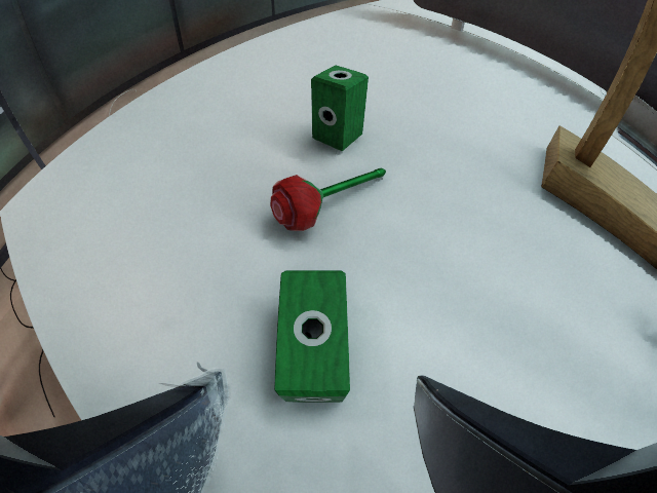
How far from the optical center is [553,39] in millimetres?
342

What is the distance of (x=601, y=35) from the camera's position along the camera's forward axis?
27.7cm

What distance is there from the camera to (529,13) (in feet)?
1.108

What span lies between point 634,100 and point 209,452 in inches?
24.69

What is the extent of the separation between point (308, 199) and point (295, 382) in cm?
9.1

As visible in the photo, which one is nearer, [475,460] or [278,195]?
[475,460]

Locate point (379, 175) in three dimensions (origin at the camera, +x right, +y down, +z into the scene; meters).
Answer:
(0.034, -0.047, 0.202)

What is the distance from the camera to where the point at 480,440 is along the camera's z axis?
0.140 ft

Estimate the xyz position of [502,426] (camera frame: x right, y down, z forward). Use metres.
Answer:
(0.031, 0.032, 0.043)

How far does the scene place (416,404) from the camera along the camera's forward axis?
0.252ft

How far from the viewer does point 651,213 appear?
0.537 ft

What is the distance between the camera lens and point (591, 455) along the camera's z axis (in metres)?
0.027

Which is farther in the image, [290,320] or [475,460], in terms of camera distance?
[290,320]

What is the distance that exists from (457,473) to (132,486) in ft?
0.198

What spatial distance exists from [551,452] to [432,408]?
3.3cm

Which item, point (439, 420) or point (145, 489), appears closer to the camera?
point (145, 489)

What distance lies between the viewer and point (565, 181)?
0.192m
